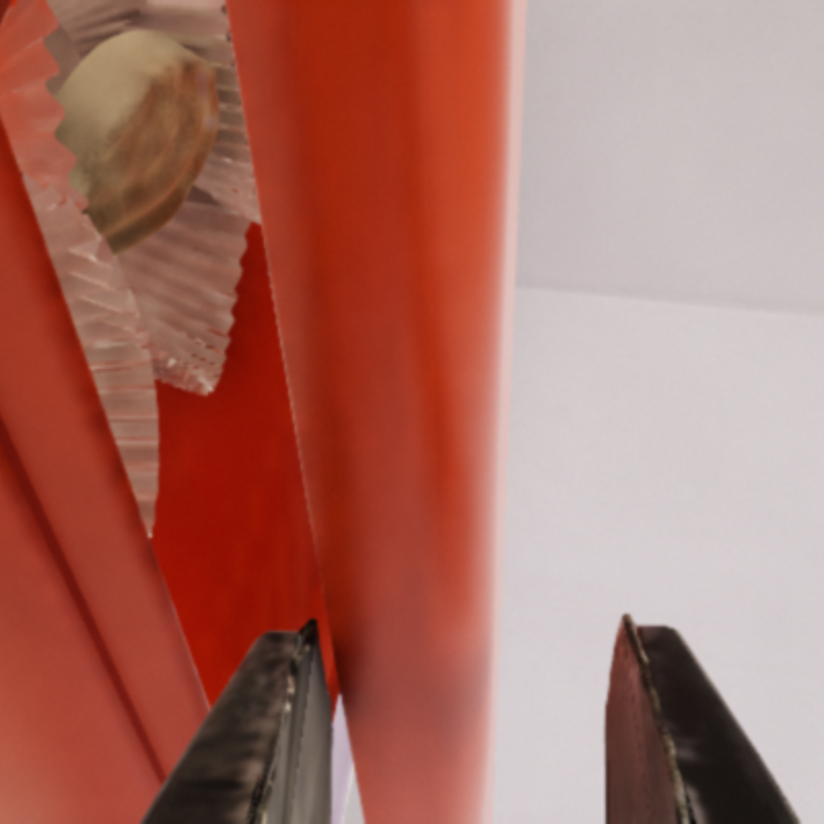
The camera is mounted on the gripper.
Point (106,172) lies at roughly 18.6 cm from the camera.
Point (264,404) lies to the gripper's left.
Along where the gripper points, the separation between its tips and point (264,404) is 11.3 cm.
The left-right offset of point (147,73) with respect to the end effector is 4.9 cm left.
